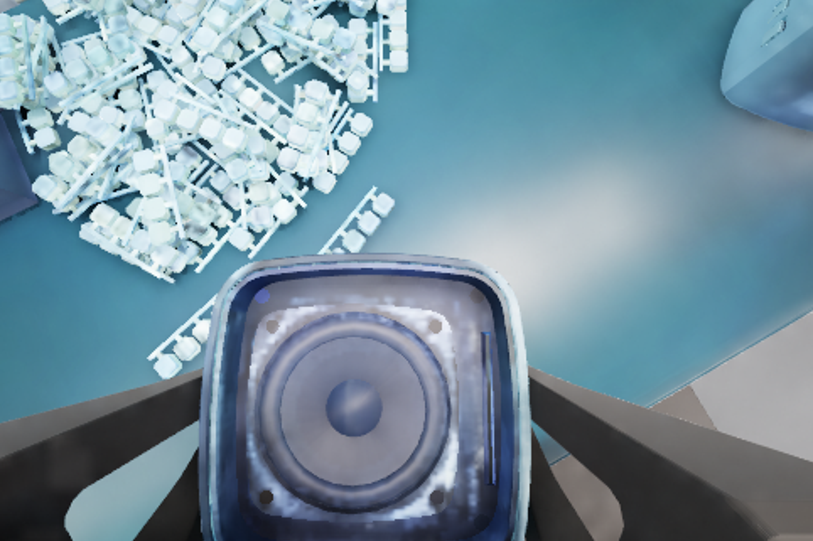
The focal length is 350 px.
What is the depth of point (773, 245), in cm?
19.8
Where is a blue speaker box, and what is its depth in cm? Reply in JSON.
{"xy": [410, 427], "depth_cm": 8.6}
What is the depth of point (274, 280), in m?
0.090
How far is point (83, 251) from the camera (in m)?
0.198
